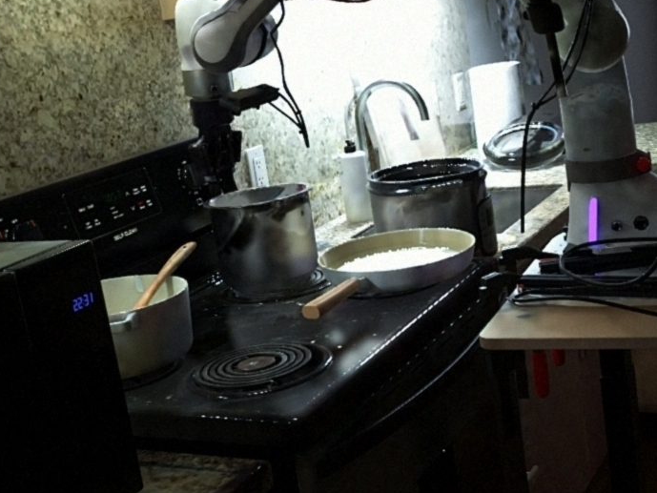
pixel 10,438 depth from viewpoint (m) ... 1.21
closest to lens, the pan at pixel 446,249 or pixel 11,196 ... pixel 11,196
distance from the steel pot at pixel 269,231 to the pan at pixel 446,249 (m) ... 0.35
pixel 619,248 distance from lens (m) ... 1.69
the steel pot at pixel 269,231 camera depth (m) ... 1.99
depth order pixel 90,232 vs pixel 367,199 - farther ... pixel 367,199
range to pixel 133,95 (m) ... 2.20
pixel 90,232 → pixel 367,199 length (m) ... 1.02
